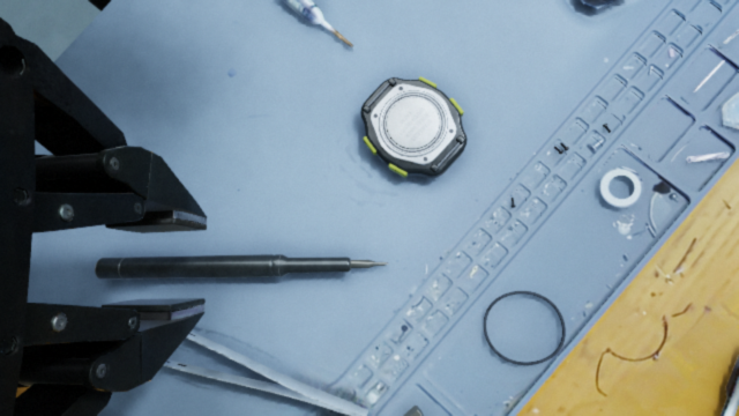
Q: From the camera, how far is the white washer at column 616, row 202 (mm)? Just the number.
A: 181
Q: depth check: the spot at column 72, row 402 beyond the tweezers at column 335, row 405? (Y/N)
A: N
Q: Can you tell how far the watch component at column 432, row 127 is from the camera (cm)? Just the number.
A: 18.5
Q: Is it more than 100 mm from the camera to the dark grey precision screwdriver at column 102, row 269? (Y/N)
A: Y
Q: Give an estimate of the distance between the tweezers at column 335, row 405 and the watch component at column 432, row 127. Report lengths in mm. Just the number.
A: 125
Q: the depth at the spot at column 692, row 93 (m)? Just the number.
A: 0.187
